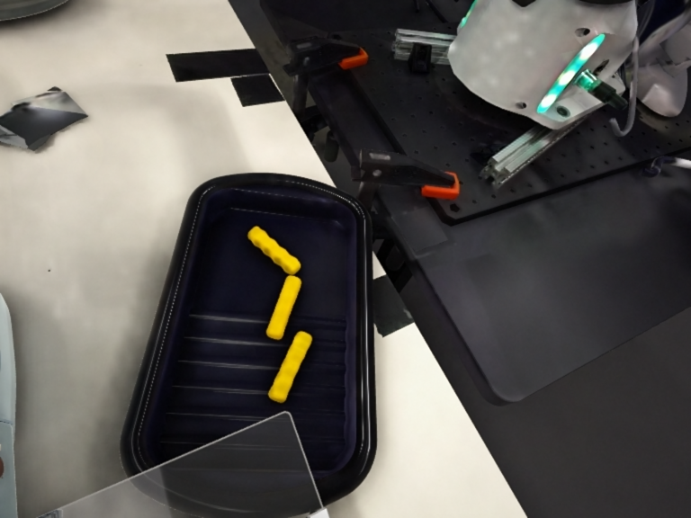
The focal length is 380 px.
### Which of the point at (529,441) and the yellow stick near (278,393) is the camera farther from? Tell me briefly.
The point at (529,441) lies farther out.

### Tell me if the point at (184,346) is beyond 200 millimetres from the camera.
yes

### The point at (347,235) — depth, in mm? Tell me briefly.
The camera is 353 millimetres from the point at (347,235).

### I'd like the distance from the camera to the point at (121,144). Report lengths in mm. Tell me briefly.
359 millimetres from the camera.

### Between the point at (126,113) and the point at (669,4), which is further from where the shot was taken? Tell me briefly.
The point at (669,4) is the farther one.

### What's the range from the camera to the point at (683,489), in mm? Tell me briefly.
Roughly 1060 millimetres from the viewpoint.

